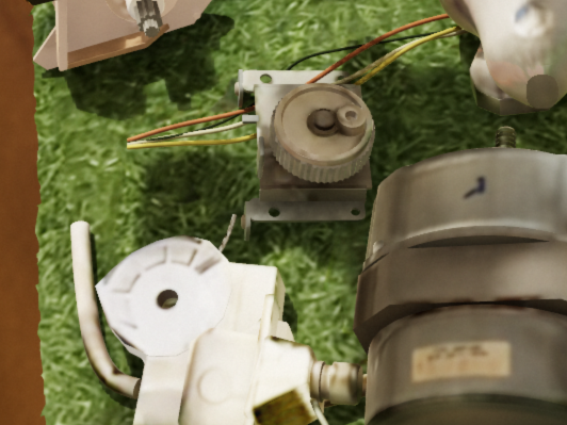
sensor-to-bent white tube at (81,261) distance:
46.5 cm
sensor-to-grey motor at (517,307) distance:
34.6 cm
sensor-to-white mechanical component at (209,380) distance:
40.2 cm
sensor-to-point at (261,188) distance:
45.8 cm
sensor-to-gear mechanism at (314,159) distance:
43.8 cm
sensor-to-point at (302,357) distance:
38.9 cm
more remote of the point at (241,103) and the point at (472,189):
The point at (241,103)
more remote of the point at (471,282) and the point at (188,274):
The point at (188,274)
